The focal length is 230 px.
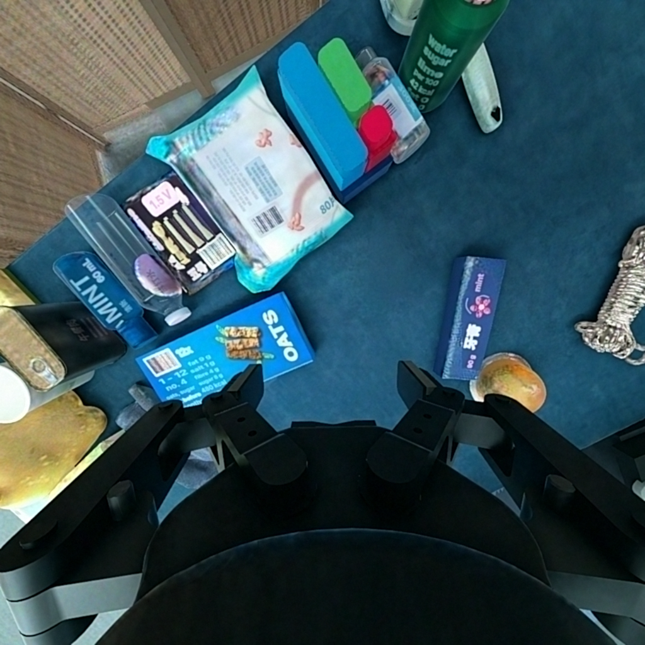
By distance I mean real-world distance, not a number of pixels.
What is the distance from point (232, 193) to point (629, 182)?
0.488 metres

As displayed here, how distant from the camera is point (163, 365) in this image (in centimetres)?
30.4

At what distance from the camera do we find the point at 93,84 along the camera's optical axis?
0.736m

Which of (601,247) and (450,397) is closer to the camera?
(450,397)

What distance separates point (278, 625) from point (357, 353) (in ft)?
1.059

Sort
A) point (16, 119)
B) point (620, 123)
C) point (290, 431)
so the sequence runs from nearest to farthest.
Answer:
point (290, 431), point (620, 123), point (16, 119)

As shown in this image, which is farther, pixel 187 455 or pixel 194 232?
pixel 194 232

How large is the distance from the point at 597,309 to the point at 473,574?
0.475m

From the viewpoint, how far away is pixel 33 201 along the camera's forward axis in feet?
2.231

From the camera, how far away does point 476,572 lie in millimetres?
22

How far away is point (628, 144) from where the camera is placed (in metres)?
0.280

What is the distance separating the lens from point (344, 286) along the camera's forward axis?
0.318m

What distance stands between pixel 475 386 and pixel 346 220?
302 mm

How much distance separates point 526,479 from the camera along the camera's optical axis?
71mm

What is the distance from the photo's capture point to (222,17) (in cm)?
69.7

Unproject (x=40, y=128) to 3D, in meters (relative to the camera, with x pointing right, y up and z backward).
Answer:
(-0.894, 0.615, -0.726)

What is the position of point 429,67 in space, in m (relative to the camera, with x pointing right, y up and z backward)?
(0.101, 0.242, -0.217)
